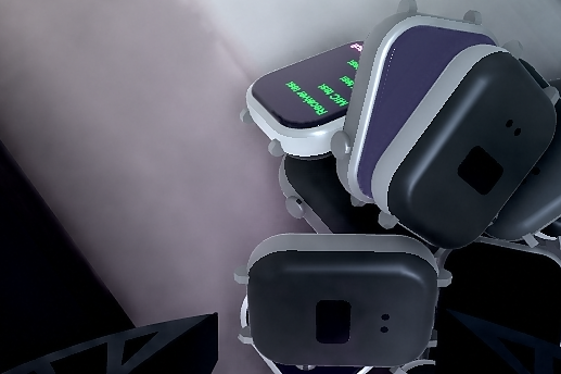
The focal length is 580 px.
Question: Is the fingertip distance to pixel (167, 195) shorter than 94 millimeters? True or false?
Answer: True

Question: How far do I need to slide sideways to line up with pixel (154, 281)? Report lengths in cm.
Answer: Close to 4.9 centimeters to the left.

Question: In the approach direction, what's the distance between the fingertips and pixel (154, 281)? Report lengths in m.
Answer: 0.047 meters more.

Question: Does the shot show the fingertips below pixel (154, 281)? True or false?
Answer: True.

